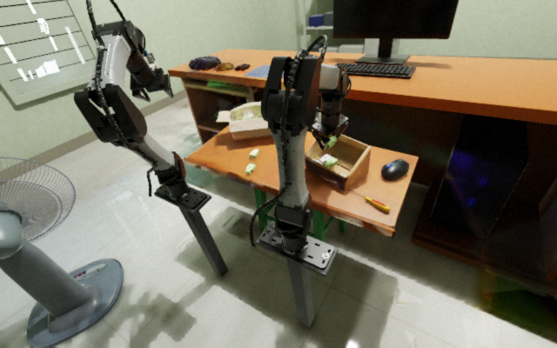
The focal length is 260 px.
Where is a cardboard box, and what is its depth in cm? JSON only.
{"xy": [252, 123], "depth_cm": 110.1}
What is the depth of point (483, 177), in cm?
104.2
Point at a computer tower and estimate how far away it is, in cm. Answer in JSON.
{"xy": [482, 163], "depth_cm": 101.6}
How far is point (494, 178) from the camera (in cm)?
102.0
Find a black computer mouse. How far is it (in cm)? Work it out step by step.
Location: (390, 169)
Opposite edges: (382, 175), (409, 164)
Span in pixels = sqrt((409 - 382)**2 + (175 - 164)**2) = 29 px
Actual span ~ 10.2 cm
Depth = focal length * actual span / span in pixels = 260 * 10.2 / 29 = 91.4 cm
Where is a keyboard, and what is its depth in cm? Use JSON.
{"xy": [373, 70], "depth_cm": 110.4}
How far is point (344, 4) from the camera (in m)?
1.227
